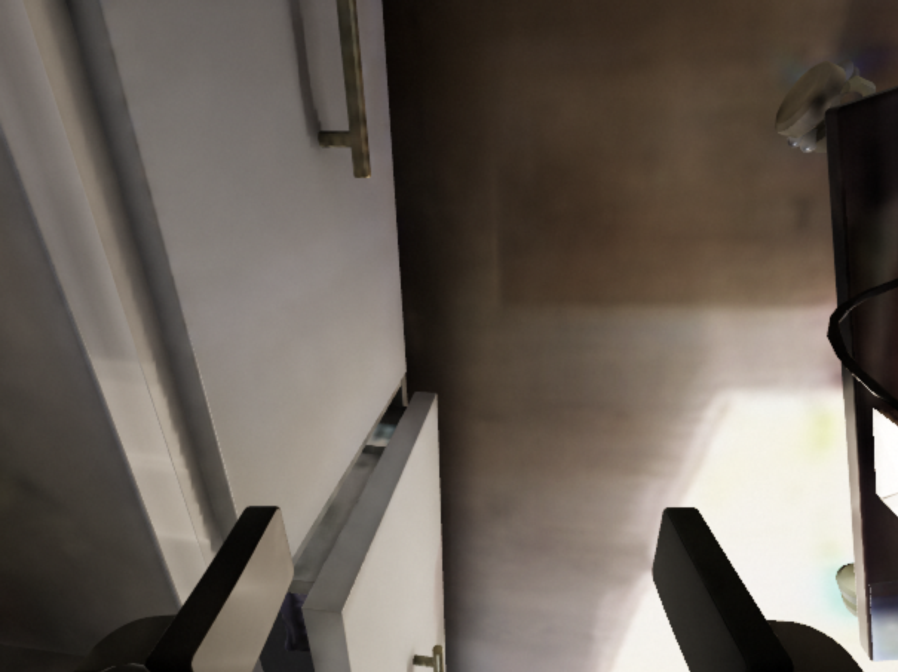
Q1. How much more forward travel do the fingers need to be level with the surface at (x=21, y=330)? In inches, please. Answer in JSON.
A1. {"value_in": 1.3}

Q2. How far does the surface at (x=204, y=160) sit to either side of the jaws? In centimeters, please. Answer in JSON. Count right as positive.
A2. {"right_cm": -9.8}

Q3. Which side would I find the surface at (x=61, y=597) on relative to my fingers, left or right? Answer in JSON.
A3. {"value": "left"}

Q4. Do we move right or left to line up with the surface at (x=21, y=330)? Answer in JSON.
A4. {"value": "left"}

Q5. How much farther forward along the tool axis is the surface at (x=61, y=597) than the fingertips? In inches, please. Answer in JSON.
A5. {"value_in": 1.6}

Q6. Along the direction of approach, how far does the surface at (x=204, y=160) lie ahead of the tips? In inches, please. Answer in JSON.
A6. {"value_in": 3.4}

